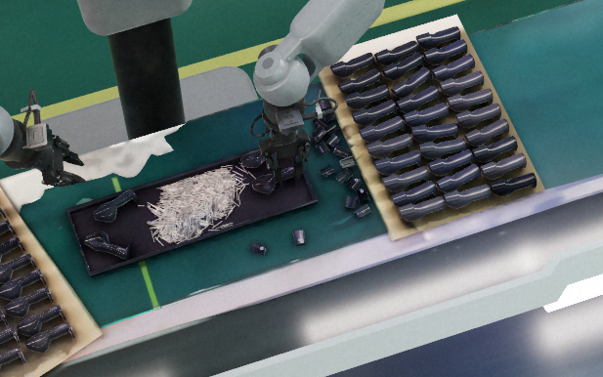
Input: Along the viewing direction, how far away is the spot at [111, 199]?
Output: It's 2.95m away.
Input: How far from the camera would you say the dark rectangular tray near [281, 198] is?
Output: Maybe 2.95m.
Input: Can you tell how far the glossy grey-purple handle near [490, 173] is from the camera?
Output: The camera is 2.94m from the glossy grey-purple handle near [490, 173].
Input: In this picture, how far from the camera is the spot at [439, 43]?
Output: 3.10m, roughly.
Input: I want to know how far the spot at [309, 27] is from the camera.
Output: 2.63m or so.
